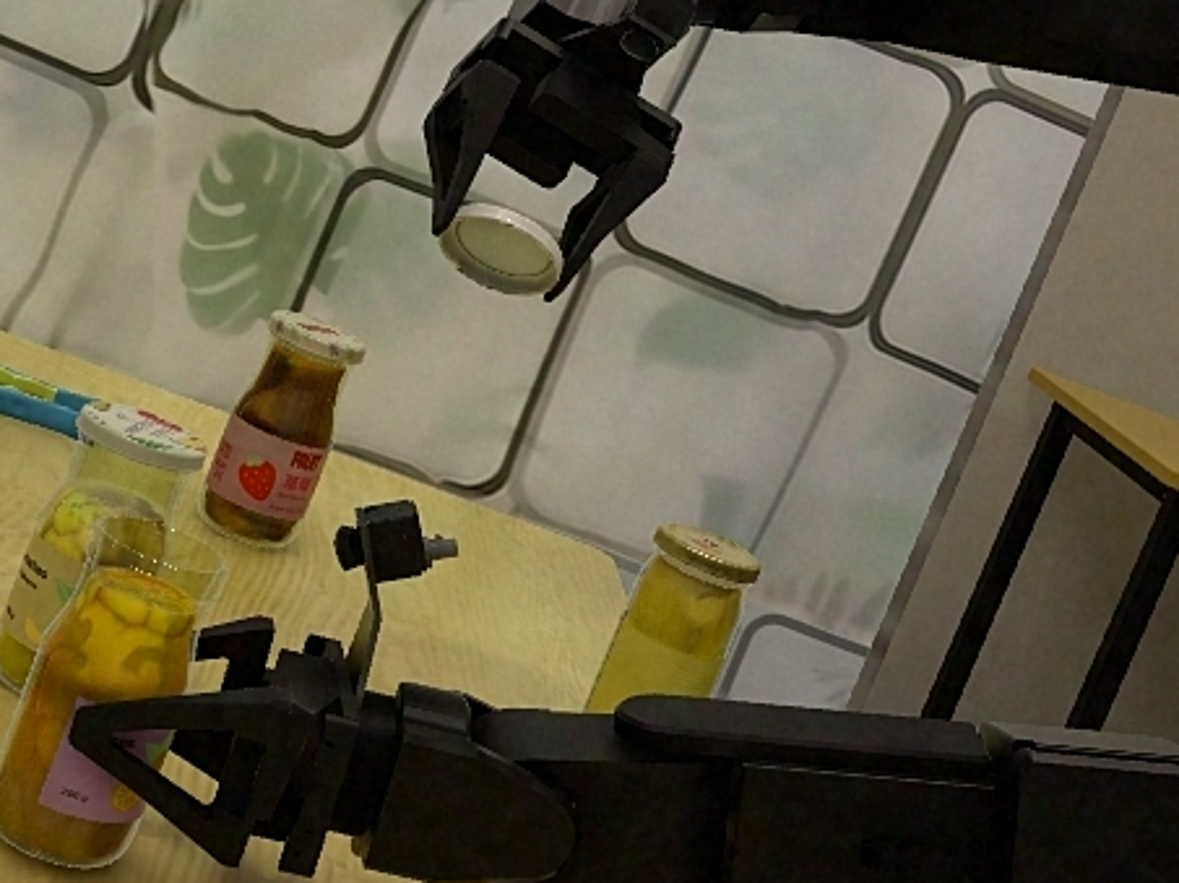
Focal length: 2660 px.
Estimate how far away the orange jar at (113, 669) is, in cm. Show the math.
Real size ≈ 13.5 cm
Edge pixels: (44, 859), (167, 526)
Apparent size = sqrt((167 - 44)^2 + (859 - 526)^2) = 355 px
Distance = focal length * real size / apparent size = 2660 * 13.5 / 355 = 101.2 cm
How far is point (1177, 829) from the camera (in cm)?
101.9
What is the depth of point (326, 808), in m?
1.000
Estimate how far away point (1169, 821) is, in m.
1.019
